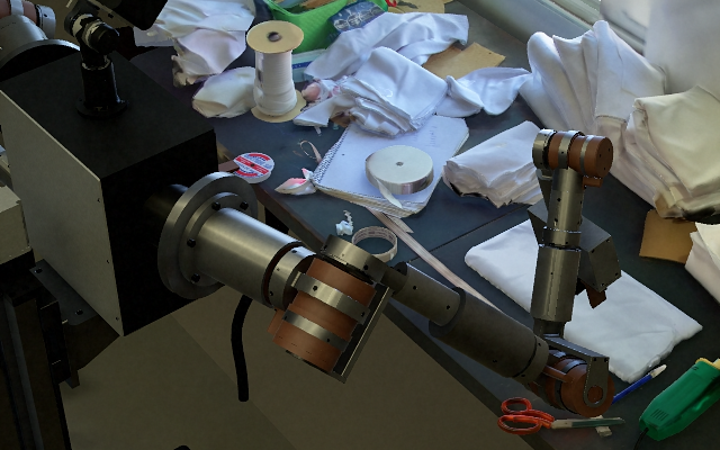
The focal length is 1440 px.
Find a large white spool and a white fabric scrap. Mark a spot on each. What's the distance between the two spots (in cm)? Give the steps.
Large white spool: at (271, 90), depth: about 283.3 cm
White fabric scrap: at (331, 97), depth: about 286.1 cm
Difference in the image plane: about 11.7 cm
Depth difference = 286.1 - 283.3 = 2.8 cm
Straight-line distance = sqrt(difference in the image plane^2 + depth difference^2) = sqrt(11.7^2 + 2.8^2) = 12.0 cm
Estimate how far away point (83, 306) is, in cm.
205.4
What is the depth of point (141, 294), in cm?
198.4
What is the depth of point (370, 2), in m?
3.031
